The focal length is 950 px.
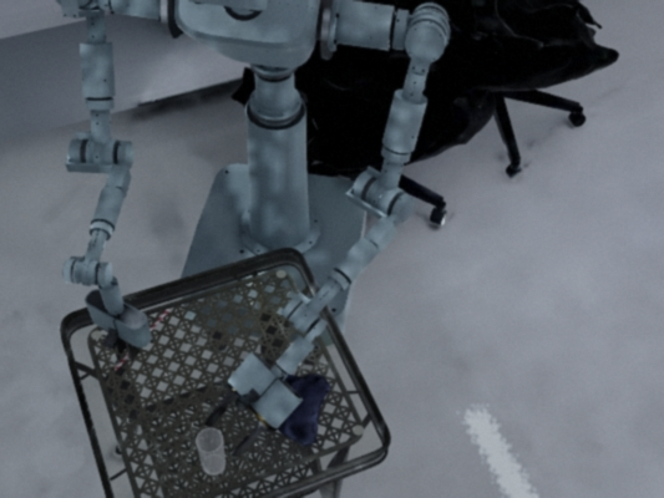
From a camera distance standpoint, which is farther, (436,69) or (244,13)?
(436,69)

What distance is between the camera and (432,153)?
10.169 ft

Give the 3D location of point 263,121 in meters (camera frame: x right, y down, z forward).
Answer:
(-0.179, -0.334, 2.482)

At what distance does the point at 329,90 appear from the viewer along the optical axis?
10.455 ft

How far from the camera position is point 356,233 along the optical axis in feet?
9.582

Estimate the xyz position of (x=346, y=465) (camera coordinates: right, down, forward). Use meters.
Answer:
(0.034, 0.485, 2.121)

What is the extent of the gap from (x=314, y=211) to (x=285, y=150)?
0.459 m

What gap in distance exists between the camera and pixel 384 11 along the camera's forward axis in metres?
1.990

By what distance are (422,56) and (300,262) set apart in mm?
731

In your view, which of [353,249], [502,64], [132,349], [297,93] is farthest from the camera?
[502,64]

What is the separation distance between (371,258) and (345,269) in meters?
0.070

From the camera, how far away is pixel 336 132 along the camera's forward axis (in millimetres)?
3141

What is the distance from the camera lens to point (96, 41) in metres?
2.160

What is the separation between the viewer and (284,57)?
2077mm

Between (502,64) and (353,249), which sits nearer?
(353,249)

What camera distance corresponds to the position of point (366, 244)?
2.093 metres

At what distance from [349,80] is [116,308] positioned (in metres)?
1.478
